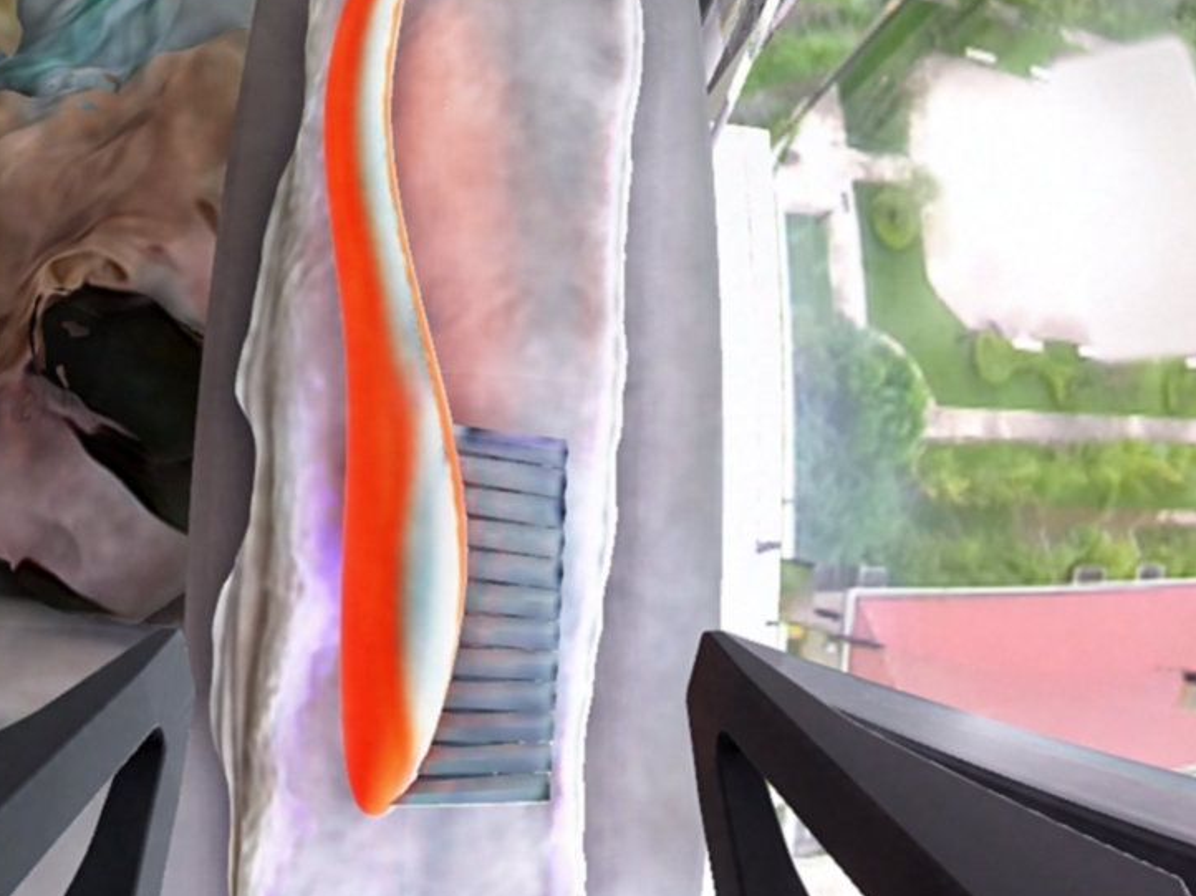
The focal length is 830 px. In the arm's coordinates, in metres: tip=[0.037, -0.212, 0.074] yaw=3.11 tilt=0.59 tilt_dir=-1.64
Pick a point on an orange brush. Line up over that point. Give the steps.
Orange brush: pixel (439, 724)
Going straight down, the gripper lands at: (435, 642)
Error right in the image: about 0.001 m
Error up in the image: about -0.017 m
Image right, in the arm's axes = (cos(yaw), sin(yaw)) = (cos(3.11), sin(3.11)) = (-1.000, 0.032)
Image up, in the arm's axes = (-sin(yaw), cos(yaw)) = (-0.032, -1.000)
Move = error right * image right + error up * image up = 0.001 * (-1.000, 0.032) + (-0.017) * (-0.032, -1.000) = (0.000, 0.017) m
Goal = tip + move = (0.037, -0.212) + (0.000, 0.017) = (0.037, -0.195) m
Distance to move = sqrt(0.000^2 + 0.017^2) = 0.017 m
Already lined up (within 0.02 m)? 0.017 < 0.02, so yes
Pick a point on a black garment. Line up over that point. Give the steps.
Black garment: pixel (135, 351)
Going straight down, the gripper lands at: (435, 642)
Error right in the image: about -0.111 m
Error up in the image: about 0.077 m
Image right, in the arm's axes = (cos(yaw), sin(yaw)) = (cos(3.11), sin(3.11)) = (-1.000, 0.032)
Image up, in the arm's axes = (-sin(yaw), cos(yaw)) = (-0.032, -1.000)
Move = error right * image right + error up * image up = -0.111 * (-1.000, 0.032) + 0.077 * (-0.032, -1.000) = (0.109, -0.081) m
Goal = tip + move = (0.037, -0.212) + (0.109, -0.081) = (0.146, -0.293) m
Distance to move = sqrt(0.109^2 + (-0.081)^2) = 0.136 m
Already lined up (within 0.02 m)? 0.136 >= 0.02, so no
